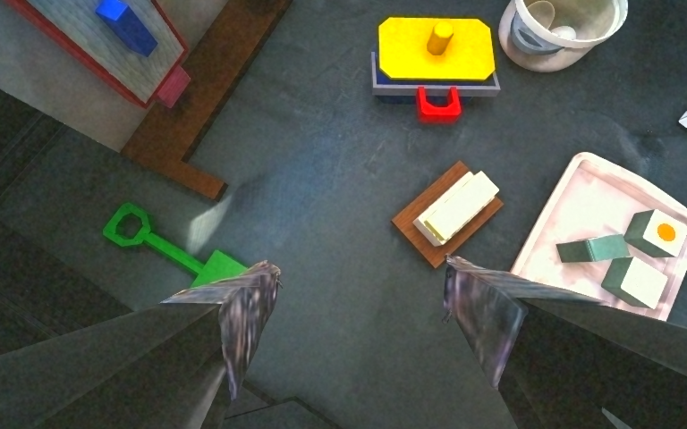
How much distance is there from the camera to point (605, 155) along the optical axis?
1.037ft

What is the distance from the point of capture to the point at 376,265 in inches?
11.24

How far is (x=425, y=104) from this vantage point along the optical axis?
0.897 ft

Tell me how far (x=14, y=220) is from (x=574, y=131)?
63.8 centimetres

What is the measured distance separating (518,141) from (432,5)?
0.214m

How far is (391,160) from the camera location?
1.019ft

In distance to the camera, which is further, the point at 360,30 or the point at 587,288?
the point at 360,30

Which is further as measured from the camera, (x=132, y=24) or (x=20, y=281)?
(x=20, y=281)

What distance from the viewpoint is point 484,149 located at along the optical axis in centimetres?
31.5

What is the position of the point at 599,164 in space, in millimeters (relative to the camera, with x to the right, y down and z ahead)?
(286, -55, 300)

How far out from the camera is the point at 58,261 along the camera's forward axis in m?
0.283

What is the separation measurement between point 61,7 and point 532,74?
0.452m

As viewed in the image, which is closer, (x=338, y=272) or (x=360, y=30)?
(x=338, y=272)

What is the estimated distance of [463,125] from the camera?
0.321m

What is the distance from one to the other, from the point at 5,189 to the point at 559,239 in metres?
0.601

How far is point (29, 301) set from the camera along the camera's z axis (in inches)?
10.09

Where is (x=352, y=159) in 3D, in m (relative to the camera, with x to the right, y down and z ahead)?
(0.011, -0.063, 0.310)
